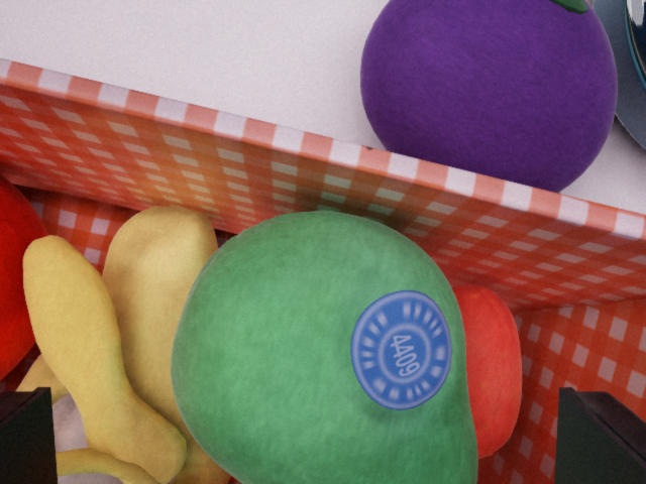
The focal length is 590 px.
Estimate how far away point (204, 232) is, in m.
0.169
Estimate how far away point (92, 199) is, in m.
0.197
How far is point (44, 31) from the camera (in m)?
0.205
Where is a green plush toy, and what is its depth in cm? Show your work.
Pixel: (384, 361)
Endpoints: (172, 347), (466, 347)
Size in pixels = 466 − 172 = 294 px
Real size ≈ 5.8 cm
Depth = focal length × real size ÷ size in pixels = 590 × 5.8 ÷ 294 = 11.6 cm
